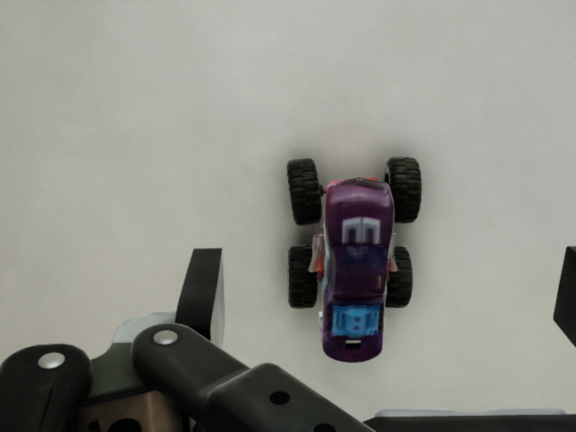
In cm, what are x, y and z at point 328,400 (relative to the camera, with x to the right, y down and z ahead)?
(0.6, 2.6, 8.7)

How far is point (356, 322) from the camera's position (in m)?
0.247

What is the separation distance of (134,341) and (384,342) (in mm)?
214

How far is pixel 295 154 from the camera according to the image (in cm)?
26.7

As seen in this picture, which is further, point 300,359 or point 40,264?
point 300,359

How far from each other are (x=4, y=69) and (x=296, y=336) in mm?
174

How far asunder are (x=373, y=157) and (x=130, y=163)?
104 mm

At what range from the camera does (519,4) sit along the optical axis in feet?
0.806

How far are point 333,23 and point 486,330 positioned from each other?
165 mm

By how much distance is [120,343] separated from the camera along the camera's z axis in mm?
118

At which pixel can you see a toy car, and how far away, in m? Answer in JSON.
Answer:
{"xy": [356, 222], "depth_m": 0.231}

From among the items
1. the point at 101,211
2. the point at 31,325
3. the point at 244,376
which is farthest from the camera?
the point at 31,325

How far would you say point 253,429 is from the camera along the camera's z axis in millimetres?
83

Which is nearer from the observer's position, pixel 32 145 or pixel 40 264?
pixel 32 145

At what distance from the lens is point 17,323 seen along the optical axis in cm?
29.5

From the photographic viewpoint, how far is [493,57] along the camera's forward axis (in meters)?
0.253

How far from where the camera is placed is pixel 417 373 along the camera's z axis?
31.4 cm

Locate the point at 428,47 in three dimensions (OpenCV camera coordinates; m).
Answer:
(0.057, -0.068, 0.251)
